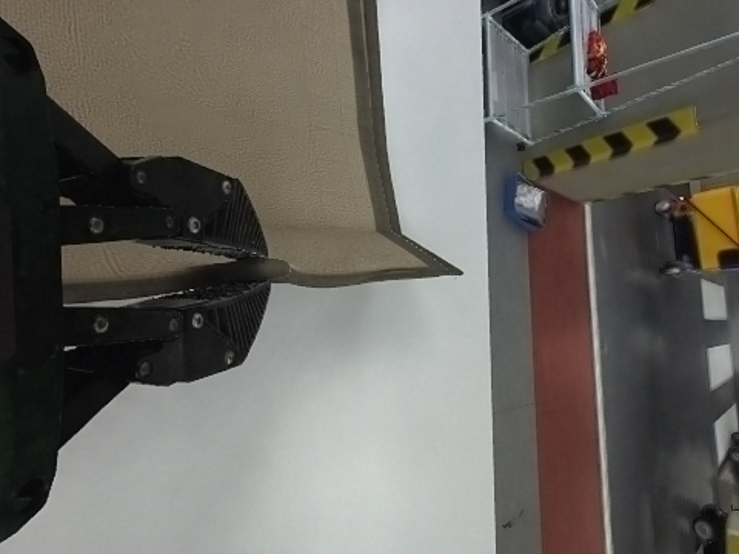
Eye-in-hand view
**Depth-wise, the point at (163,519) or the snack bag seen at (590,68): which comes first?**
The point at (163,519)

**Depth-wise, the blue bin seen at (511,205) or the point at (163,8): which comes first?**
The point at (163,8)

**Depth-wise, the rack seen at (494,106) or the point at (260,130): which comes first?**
The point at (260,130)

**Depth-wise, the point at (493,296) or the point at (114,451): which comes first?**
The point at (114,451)

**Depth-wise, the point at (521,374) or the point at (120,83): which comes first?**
The point at (120,83)

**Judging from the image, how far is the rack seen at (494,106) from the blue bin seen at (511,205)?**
47.5 cm

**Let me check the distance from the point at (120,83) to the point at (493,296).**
177.6 cm

